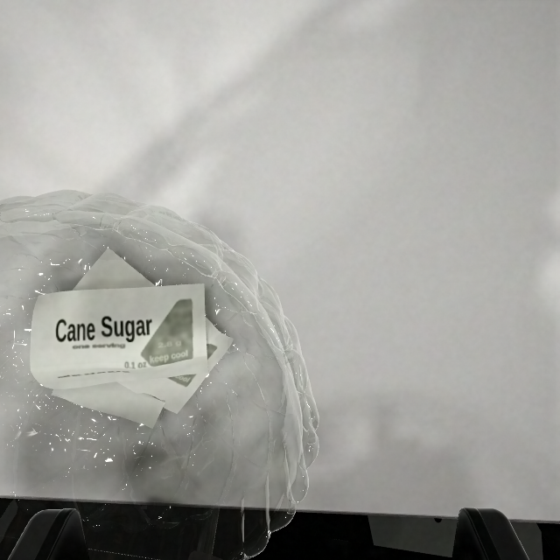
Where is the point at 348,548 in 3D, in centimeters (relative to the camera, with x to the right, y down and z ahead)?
(3.4, 13.4, 23.9)

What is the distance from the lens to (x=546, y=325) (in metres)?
0.17

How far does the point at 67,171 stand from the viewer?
5.95 inches

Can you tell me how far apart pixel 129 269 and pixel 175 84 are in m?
0.06

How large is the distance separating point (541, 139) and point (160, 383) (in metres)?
0.15

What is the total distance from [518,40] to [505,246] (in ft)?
0.21

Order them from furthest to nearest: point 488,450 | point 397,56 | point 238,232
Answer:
point 488,450 → point 238,232 → point 397,56

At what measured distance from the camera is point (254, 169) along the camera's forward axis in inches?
5.95

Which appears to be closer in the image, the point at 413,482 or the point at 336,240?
the point at 336,240

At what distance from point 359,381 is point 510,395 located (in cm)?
6.0

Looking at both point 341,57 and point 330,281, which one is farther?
point 330,281

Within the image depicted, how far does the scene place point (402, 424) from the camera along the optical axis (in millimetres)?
191

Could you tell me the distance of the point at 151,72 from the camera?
5.51 inches

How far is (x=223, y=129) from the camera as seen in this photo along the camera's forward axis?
14.7 centimetres

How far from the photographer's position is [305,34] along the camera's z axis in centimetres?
13.6

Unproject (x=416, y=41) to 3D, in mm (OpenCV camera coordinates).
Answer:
(39, -69, 137)

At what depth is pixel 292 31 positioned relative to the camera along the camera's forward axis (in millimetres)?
136
